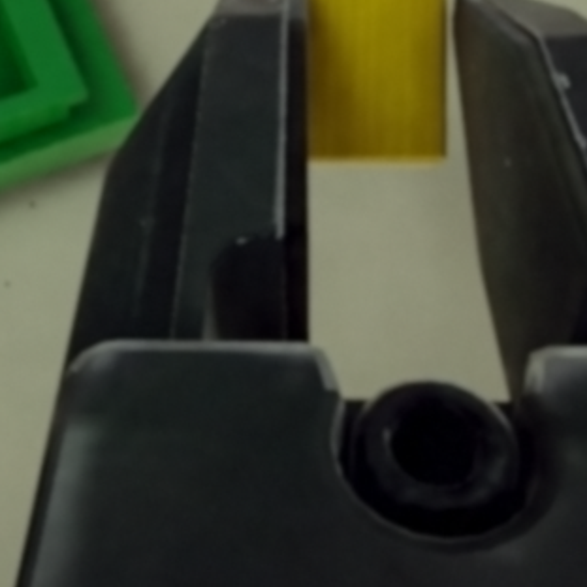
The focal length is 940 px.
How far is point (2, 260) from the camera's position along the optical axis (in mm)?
149

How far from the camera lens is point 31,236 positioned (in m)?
0.151

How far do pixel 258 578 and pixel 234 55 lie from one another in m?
0.051

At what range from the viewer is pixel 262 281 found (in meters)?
0.063

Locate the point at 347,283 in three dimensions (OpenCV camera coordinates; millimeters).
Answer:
(9, -2, 160)

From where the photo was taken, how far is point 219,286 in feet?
0.200

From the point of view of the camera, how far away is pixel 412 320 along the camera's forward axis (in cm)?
16.1

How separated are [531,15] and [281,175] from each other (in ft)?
0.110

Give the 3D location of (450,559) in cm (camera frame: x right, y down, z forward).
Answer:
(0.4, 0.7, 2.8)

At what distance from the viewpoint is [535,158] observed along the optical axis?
0.072m

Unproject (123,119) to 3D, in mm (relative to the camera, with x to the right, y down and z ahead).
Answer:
(-27, -27, 145)

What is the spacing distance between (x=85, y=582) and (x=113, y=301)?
0.037 meters

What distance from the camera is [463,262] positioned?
6.51 inches

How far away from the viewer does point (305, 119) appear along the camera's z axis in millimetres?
68

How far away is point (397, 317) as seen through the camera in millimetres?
161
